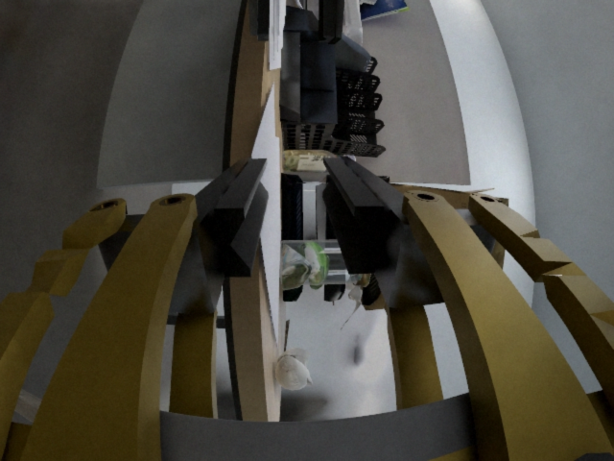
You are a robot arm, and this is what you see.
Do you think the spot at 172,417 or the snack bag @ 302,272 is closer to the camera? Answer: Looks like the spot at 172,417.
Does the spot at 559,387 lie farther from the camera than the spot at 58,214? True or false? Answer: False
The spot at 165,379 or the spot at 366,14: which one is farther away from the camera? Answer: The spot at 165,379, I'd say.
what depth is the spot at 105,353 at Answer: Somewhere near 16 millimetres.
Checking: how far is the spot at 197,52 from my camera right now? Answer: 821 millimetres.
